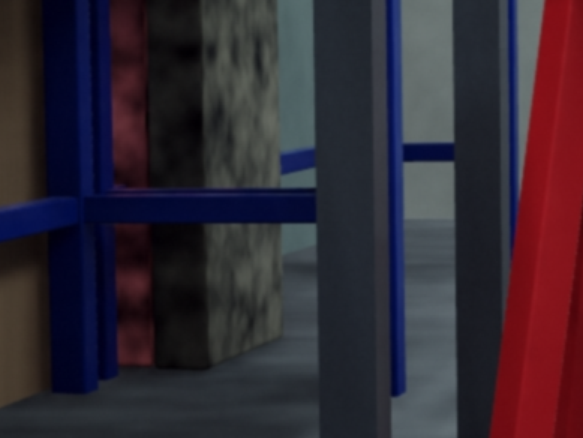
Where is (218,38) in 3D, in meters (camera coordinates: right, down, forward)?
(-0.084, -0.207, 2.693)

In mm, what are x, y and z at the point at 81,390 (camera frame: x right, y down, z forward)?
(-224, 183, 2501)

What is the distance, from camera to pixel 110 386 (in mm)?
2557

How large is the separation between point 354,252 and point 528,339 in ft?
0.515

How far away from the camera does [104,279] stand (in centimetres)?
259.6

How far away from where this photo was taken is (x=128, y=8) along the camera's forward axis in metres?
2.675

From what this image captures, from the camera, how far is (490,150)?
2078 mm

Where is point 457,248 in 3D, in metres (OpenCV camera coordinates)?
(0.149, 0.026, 2.092)

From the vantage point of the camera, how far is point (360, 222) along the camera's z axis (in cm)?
164.1

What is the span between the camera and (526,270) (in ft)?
5.631

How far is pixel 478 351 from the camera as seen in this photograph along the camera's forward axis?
2.094 metres

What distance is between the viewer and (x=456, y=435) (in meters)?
2.184

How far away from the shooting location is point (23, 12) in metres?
2.474

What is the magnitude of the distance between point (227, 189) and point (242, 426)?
0.387 metres

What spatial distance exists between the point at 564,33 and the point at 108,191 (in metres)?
0.977

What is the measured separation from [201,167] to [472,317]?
2.069 ft

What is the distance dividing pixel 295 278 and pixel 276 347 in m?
0.882
